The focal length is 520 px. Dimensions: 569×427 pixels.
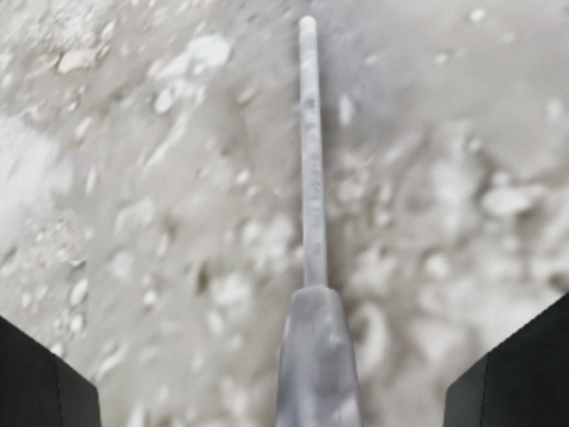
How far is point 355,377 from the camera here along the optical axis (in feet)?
0.51

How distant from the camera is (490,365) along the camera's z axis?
6.8 centimetres

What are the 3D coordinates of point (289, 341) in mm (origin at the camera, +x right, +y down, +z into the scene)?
(2, 40, 159)

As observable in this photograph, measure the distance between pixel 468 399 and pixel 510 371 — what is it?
15mm

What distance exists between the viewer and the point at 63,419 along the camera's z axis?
6.9 centimetres

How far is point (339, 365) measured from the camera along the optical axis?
0.499 ft

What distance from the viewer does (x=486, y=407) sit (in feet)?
0.23

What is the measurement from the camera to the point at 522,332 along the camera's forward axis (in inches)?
2.37

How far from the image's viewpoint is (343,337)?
0.521 feet

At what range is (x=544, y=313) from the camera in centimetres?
5.6

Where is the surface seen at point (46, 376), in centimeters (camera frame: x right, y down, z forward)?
(-3.1, 2.1, 6.5)

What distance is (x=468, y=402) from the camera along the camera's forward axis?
0.07m

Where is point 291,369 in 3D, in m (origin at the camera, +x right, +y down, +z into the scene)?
(0.002, 0.048, 0.153)
